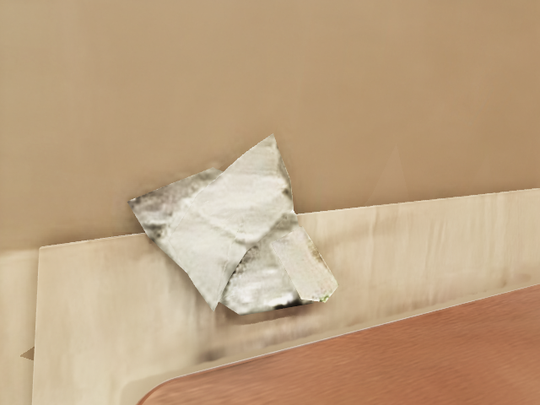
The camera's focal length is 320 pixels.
Between the point at 510,313 and the crumpled silver tape located at 235,205, what's the distance?
[A] 51 millimetres
[B] 97 millimetres
B
How far is the point at 112,292 from where the picture was taken?
[A] 10 millimetres
[B] 22 millimetres
[C] 45 millimetres
[D] 93 millimetres
D
Tell me how far into the scene the crumpled silver tape located at 235,205 sits, measured from the camera.
[A] 50 millimetres
[B] 100 millimetres
[C] 200 millimetres
B
Give me the range from the camera to the point at 400,77.
[A] 120 millimetres
[B] 57 millimetres
[C] 252 millimetres
[D] 27 millimetres
A
